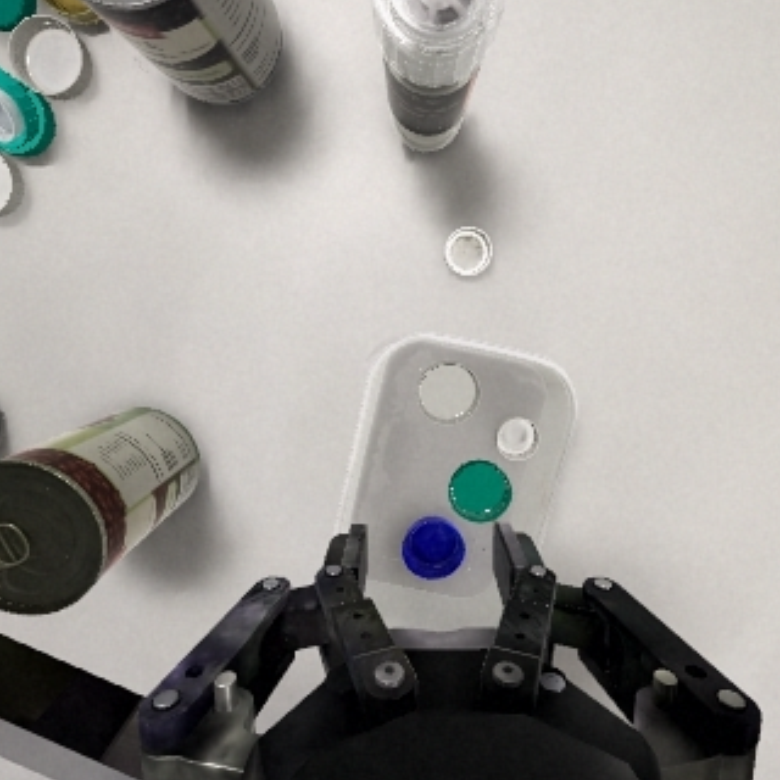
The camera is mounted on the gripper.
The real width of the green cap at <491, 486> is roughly 0.04 m.
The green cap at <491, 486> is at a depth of 0.34 m.
